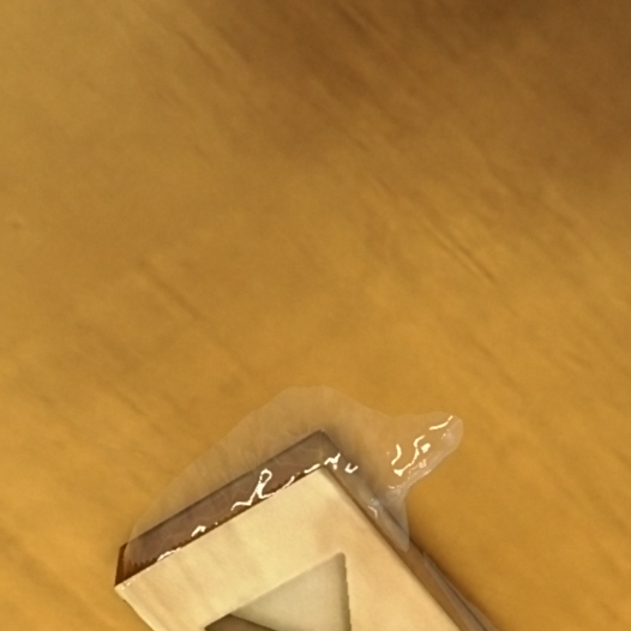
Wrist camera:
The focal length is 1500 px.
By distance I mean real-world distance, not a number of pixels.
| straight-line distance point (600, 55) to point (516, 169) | 1.0 inches. |
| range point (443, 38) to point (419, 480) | 3.7 inches. |
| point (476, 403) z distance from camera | 12.1 inches. |
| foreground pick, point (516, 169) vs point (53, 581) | Point (516, 169). |
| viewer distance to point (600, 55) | 10.8 inches. |
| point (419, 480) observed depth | 12.5 inches. |
